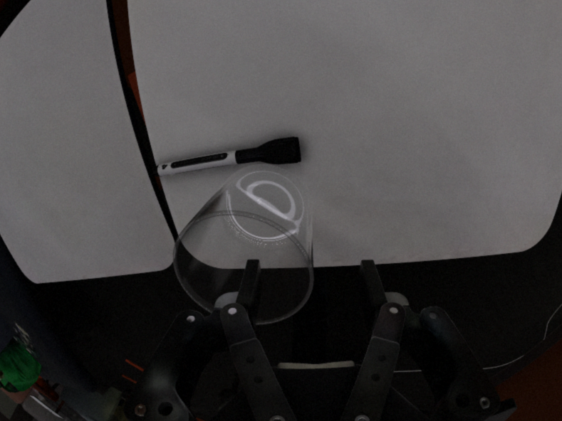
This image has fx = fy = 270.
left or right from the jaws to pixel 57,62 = left
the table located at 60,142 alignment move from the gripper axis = left by 25 centimeters / up by 8 centimeters
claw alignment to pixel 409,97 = right by 7 centimeters / up by 10 centimeters
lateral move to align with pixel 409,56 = right by 7 centimeters
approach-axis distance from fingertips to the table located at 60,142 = 8 centimeters
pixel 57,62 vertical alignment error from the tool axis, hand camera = up by 17 centimeters
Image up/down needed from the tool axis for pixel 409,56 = up
